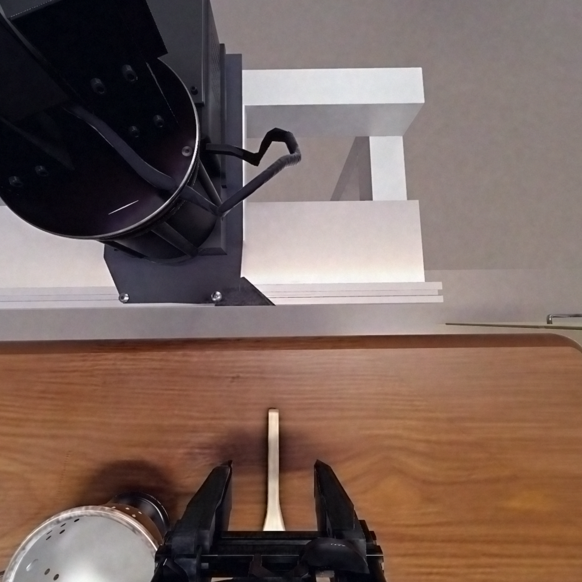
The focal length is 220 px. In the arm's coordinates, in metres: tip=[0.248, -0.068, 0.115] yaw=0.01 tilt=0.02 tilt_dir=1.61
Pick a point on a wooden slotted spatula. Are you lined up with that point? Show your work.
Wooden slotted spatula: at (273, 520)
Where the gripper would land: (274, 462)
Error right in the image: about 0.000 m
Error up in the image: about -0.039 m
Image right, in the arm's axes = (cos(yaw), sin(yaw)) = (cos(0.01), sin(0.01)) = (1.000, 0.010)
Image up, in the arm's axes = (-sin(yaw), cos(yaw)) = (-0.010, 1.000)
Move = error right * image right + error up * image up = 0.000 * (1.000, 0.010) + (-0.039) * (-0.010, 1.000) = (0.000, -0.039) m
Target = tip + move = (0.248, -0.068) + (0.000, -0.039) = (0.248, -0.107) m
Length of the move = sqrt(0.000^2 + (-0.039)^2) = 0.039 m
Lined up (within 0.02 m)? 0.039 >= 0.02, so no
